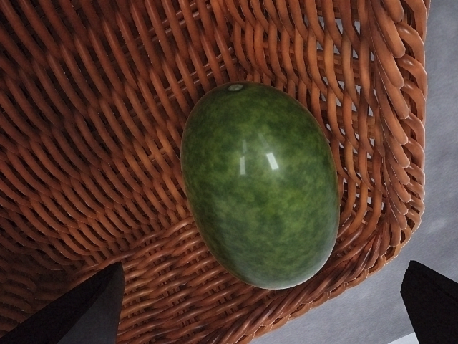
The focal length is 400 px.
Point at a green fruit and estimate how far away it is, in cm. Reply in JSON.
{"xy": [276, 160], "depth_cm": 12.0}
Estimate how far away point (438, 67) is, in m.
0.203
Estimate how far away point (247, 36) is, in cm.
13.8
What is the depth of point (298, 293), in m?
0.178
